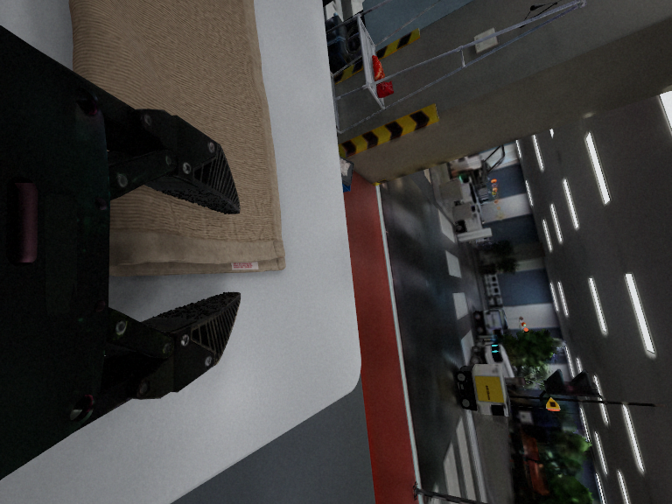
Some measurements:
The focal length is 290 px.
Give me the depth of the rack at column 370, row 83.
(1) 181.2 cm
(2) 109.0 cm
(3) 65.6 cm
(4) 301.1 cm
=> 1
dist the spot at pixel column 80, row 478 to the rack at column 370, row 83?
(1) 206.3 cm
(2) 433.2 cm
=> 1
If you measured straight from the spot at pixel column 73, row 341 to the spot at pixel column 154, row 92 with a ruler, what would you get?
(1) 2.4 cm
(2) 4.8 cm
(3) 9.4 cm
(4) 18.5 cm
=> 4
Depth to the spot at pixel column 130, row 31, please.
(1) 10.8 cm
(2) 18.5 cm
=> 2
